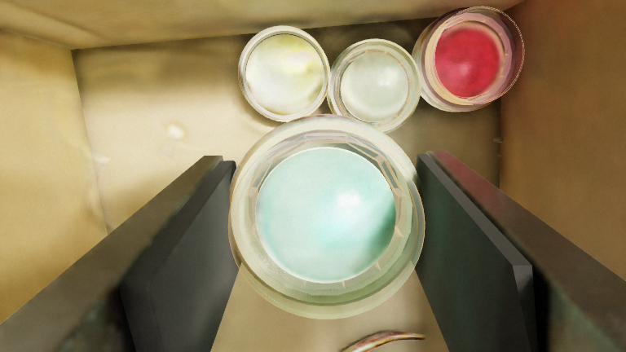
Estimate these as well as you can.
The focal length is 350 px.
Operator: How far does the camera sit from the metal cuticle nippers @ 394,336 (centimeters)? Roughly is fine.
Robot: Maybe 17 centimeters.
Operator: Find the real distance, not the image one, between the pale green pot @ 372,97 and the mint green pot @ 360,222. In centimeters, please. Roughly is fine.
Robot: Estimated: 9 centimeters.
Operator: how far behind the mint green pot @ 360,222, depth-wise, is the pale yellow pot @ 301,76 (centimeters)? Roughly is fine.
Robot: Just about 7 centimeters.
